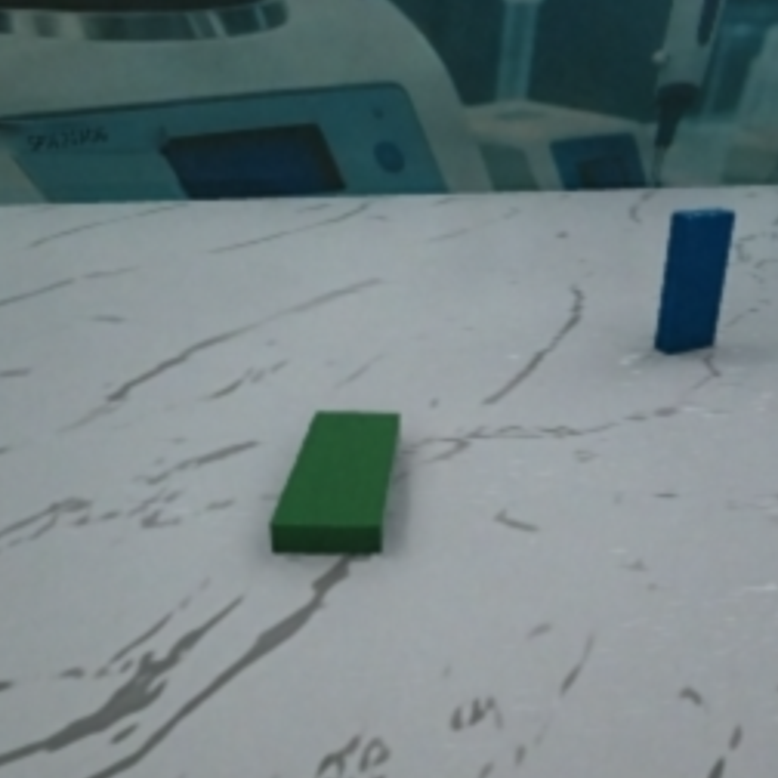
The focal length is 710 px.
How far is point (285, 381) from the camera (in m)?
0.196
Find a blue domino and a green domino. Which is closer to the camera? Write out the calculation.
Blue domino: pixel (702, 230), depth ≈ 20.8 cm
Green domino: pixel (356, 458), depth ≈ 14.6 cm
Depths: 14.6 < 20.8
Closer: green domino
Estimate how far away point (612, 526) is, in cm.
14.0
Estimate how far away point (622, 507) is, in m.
0.146
